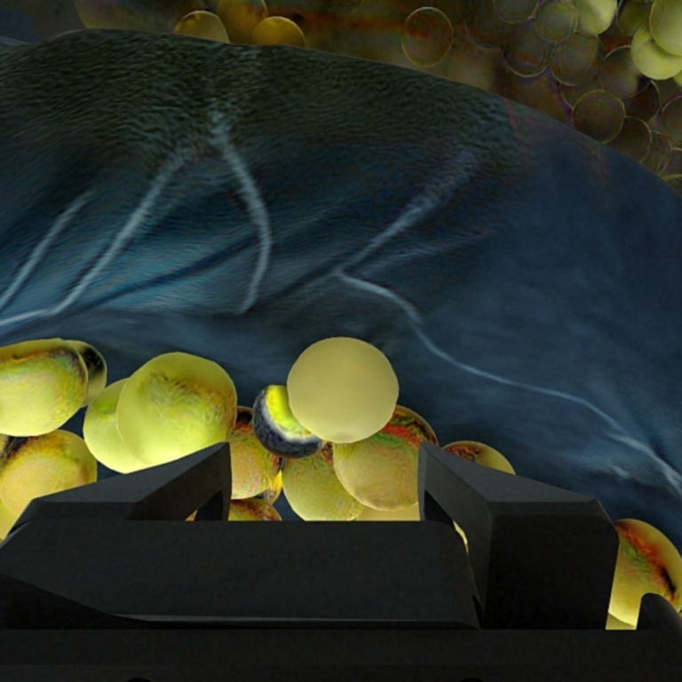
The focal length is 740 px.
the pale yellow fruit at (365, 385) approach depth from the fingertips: 0.011 meters
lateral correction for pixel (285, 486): left
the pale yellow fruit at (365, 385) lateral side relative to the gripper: right
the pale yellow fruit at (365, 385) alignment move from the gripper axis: 0.011 meters to the right, then 0.018 meters up
